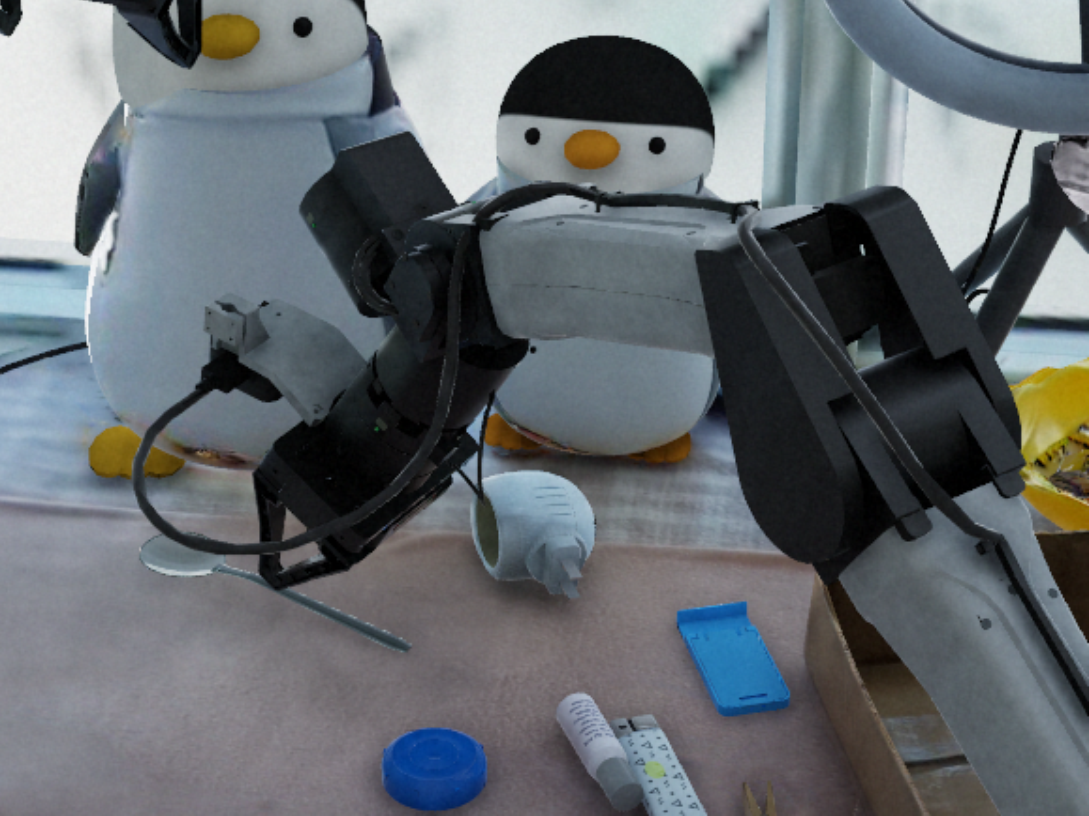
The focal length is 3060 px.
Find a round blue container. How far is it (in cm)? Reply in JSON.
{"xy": [422, 766], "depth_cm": 142.6}
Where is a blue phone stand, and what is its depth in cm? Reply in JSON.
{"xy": [738, 666], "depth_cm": 150.6}
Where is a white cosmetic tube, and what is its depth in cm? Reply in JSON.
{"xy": [580, 709], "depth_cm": 145.3}
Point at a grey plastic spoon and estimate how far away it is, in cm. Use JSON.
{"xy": [187, 561], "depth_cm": 159.9}
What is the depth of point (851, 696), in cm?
140.9
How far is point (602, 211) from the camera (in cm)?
127.8
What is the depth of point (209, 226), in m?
1.603
